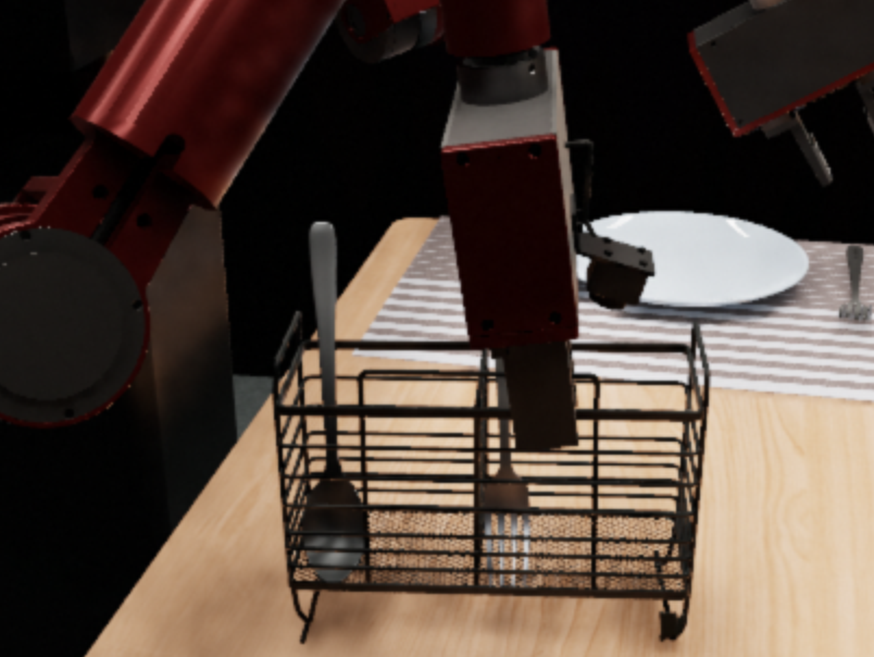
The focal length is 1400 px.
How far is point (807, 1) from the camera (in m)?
1.062
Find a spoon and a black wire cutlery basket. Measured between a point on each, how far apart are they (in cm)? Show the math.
Spoon: at (322, 238), depth ≈ 72.7 cm
Black wire cutlery basket: at (672, 618), depth ≈ 69.2 cm
Difference in the image plane ≈ 26.0 cm
Depth difference = 72.7 - 69.2 = 3.5 cm
Total distance = sqrt(difference in the image plane^2 + depth difference^2) = sqrt(26.0^2 + 3.5^2) = 26.2 cm
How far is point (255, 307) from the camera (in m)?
2.391
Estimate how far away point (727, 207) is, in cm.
223.5
